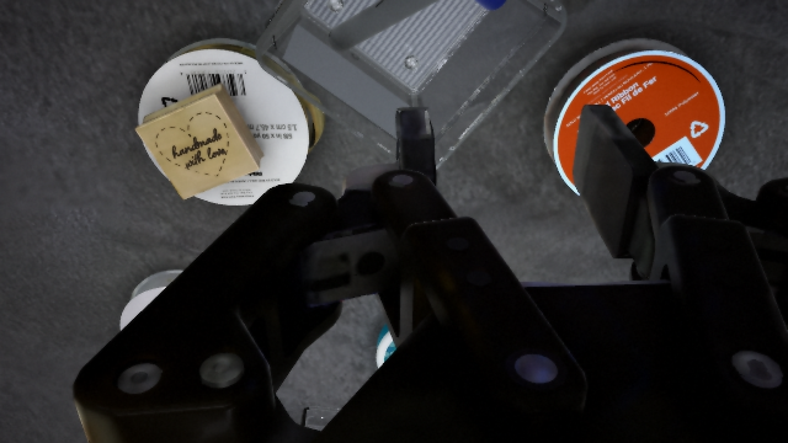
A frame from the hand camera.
1. To get the tool pointing straight at pixel (x=54, y=331), which way do I go and by how much? (in inches) Use a full sentence.
Before approaching pixel (x=54, y=331), the arm must first move 11.0 inches left and 10.1 inches down.
2. What is the remaining forward travel for the fingers to reach pixel (x=227, y=117)? (in inches) Use a full sentence.
The approach depth from the fingertips to pixel (x=227, y=117) is about 7.1 inches.
3. lateral offset of the small tan wooden block located at (x=193, y=137) from the gripper fingers? (in inches) Use a full sentence.
I need to move sideways to line up with the small tan wooden block located at (x=193, y=137), and the move is 5.4 inches left.
4. How deep is the small tan wooden block located at (x=193, y=137) relative to the fingertips, in the gripper's pointing direction? (in inches) Use a full sentence.
The small tan wooden block located at (x=193, y=137) lies ahead of the gripper tips, along the gripper axis, by 7.1 inches.
5. Is pixel (x=126, y=1) at a distance of less than 6 inches from the tips of the gripper fingers? Yes or no?
no
6. How far should the end effector advance along its axis to be level with pixel (x=54, y=331)? (in inches) Use a full sentence.
Along the gripper's pointing direction, pixel (x=54, y=331) lies ahead of the fingertips by 9.0 inches.
7. Should you shift left or right to be lined up with pixel (x=227, y=117)? Use a full sentence.
In the photo, pixel (x=227, y=117) is found to the left of the gripper.
